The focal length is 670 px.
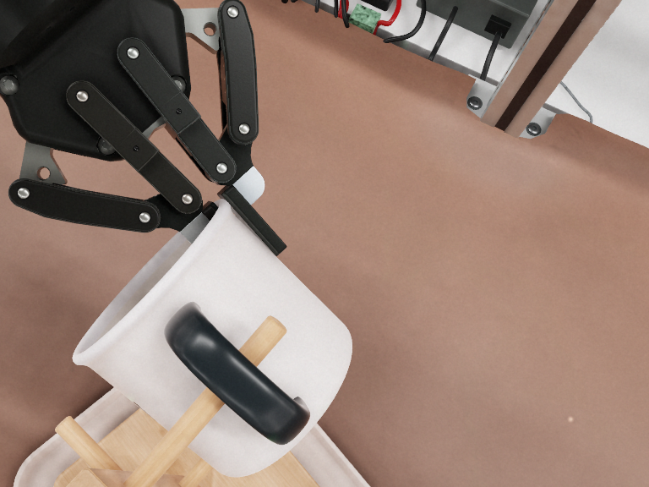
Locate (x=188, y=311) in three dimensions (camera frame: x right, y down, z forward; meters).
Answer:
(-0.048, 0.024, 0.235)

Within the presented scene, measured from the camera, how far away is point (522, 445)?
1.861 ft

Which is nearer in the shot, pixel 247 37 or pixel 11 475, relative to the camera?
pixel 247 37

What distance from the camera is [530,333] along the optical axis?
0.599 m

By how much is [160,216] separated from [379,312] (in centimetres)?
34.2

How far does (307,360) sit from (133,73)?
135 millimetres

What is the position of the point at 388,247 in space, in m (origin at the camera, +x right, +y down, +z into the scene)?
(0.058, 0.004, 0.615)

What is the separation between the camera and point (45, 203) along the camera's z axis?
26.2 centimetres

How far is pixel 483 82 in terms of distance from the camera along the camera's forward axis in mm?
674

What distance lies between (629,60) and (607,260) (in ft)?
0.752

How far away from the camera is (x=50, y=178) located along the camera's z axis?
27.0cm

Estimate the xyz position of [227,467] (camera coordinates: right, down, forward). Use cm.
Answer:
(-4.1, 9.4, 27.8)

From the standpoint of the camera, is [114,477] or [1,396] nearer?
[114,477]

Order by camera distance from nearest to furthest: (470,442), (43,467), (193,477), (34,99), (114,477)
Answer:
(114,477), (34,99), (193,477), (43,467), (470,442)

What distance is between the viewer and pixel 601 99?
2.268ft

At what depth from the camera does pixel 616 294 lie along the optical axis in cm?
61.8

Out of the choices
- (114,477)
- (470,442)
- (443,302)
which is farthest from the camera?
(443,302)

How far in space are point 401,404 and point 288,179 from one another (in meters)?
0.229

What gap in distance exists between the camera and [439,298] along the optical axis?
603 millimetres

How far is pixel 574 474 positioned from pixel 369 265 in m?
0.243

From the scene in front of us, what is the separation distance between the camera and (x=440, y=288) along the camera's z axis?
0.606m

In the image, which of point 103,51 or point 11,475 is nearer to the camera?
point 103,51

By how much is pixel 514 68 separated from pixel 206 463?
397mm
